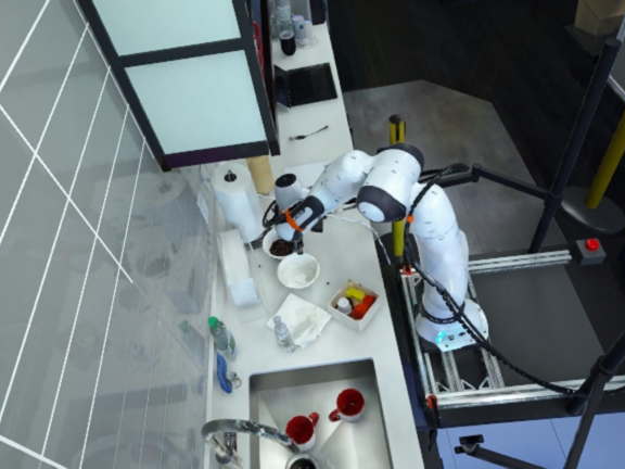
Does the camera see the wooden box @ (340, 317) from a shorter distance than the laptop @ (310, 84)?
Yes
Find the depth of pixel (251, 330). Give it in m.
About 1.70 m
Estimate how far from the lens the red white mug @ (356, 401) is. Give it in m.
About 1.64 m
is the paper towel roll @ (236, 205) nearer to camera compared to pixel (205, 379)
No
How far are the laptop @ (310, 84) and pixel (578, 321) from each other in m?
About 1.68 m
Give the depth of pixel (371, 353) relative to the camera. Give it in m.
About 1.59 m
